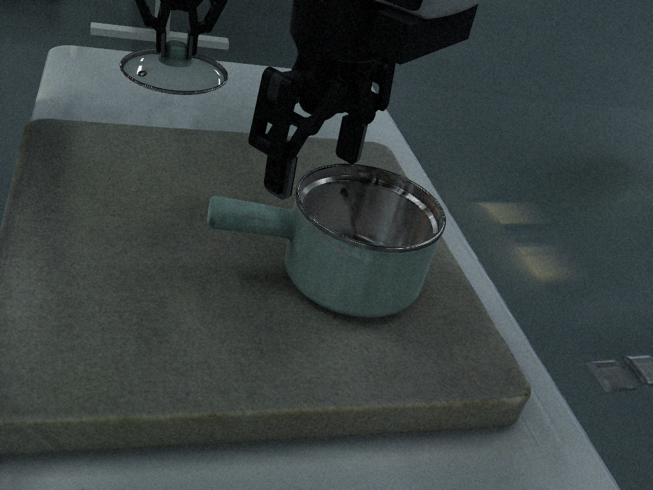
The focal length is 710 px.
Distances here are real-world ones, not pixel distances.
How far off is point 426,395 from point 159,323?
0.26 meters

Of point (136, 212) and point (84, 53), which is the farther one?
point (84, 53)

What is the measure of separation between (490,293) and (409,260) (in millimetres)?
246

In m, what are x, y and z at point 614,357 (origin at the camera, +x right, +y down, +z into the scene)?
(0.862, 0.337, 2.112)

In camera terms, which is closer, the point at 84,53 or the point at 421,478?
the point at 421,478

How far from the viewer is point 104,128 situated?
37.41 inches

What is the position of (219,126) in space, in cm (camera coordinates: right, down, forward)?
(-17.1, -18.9, 112.1)

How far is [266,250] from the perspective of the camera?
799 mm

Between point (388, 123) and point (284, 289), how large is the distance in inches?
23.37

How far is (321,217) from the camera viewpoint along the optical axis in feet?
2.65

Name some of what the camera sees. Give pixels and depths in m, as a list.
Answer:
- clear glass lid [145, 71]: 1.013 m
- green pot [349, 265]: 0.684 m

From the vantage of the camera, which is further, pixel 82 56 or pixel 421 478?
pixel 82 56

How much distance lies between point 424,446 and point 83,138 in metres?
0.58

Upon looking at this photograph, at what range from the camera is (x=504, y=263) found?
241.4 centimetres

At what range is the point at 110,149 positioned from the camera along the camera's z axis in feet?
2.98

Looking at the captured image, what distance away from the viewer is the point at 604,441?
1822 millimetres

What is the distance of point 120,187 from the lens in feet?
2.77

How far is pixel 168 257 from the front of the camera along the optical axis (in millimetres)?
754
